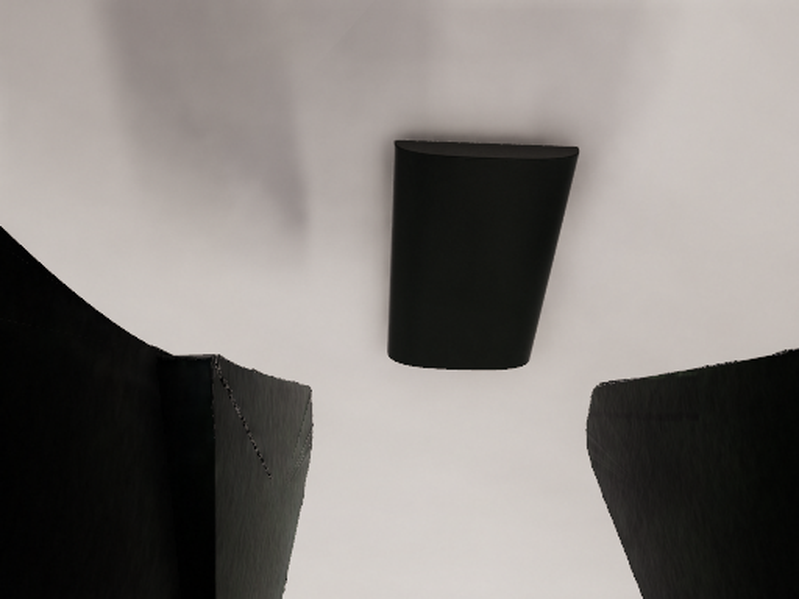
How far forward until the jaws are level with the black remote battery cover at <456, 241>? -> 0.042 m ahead.
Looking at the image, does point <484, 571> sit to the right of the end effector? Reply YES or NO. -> YES.
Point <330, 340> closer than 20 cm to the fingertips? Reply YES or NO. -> YES.
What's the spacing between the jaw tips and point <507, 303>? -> 0.050 m away.
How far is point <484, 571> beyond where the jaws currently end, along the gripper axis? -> Still 0.072 m.
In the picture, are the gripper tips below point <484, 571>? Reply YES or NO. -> NO.
